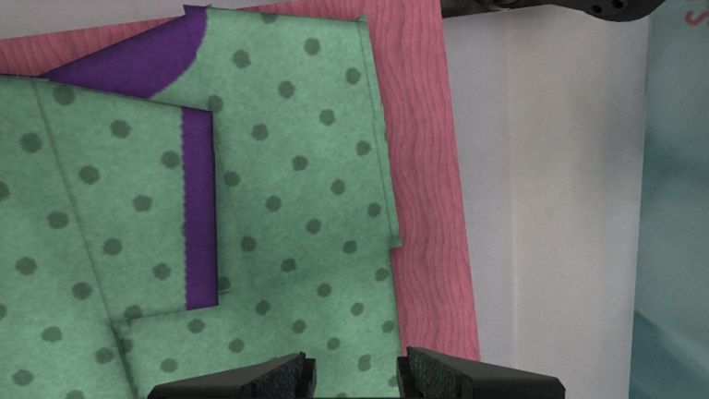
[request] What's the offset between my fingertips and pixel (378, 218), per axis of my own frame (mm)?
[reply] 13 mm right, 43 mm up and 90 mm forward to reach pixel (378, 218).
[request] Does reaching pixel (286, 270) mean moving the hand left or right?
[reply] Left!
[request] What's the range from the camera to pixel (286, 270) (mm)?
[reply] I'd estimate 246 mm.
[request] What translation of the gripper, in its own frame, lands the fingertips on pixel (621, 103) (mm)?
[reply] Travel 249 mm right, 120 mm up and 263 mm forward.
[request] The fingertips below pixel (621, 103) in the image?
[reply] Yes.
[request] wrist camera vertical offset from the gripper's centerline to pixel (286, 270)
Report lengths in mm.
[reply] You need 16 mm up.
